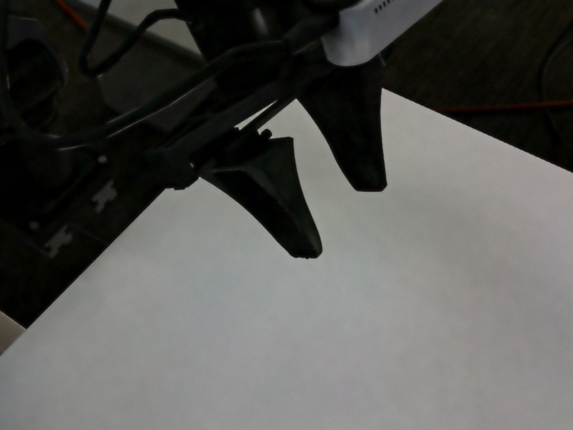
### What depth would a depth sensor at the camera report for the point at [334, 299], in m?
0.800 m.

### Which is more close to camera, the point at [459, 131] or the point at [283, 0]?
The point at [283, 0].

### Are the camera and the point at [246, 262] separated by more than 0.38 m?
Yes.

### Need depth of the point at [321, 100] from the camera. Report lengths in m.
0.435 m.

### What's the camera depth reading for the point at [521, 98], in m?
1.993 m.

